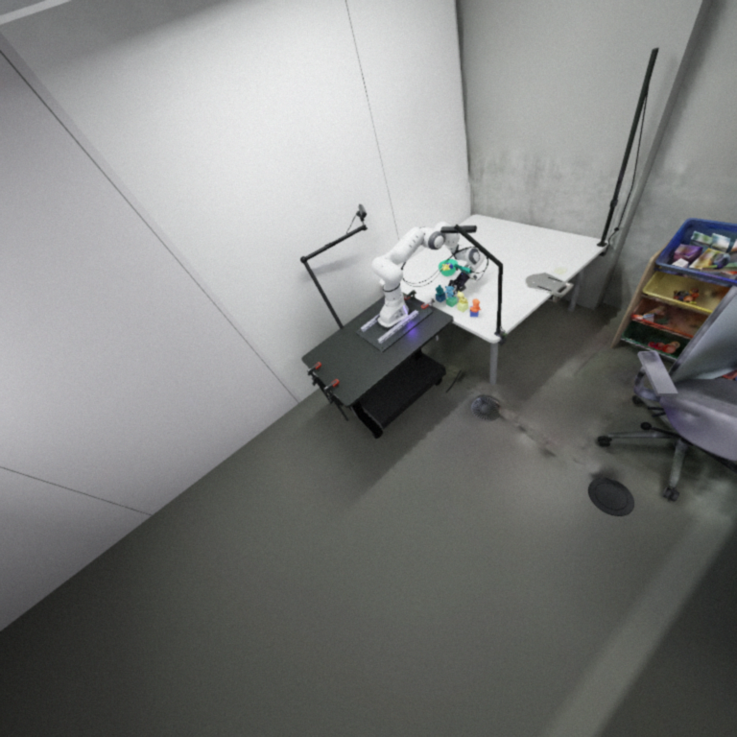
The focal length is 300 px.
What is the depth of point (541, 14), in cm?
167.5
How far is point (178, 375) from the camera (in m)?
2.03
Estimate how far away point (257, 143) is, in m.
1.64
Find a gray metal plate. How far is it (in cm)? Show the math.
Pixel: (563, 288)
Edges: (527, 278), (566, 294)
Span in pixels = sqrt((566 - 527)**2 + (294 - 278)**2) = 42 px
Actual span ~ 28.1 cm
Distance = focal length * actual span / span in pixels = 300 * 28.1 / 42 = 200.7 cm
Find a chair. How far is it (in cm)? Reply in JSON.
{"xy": [707, 413], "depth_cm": 141.7}
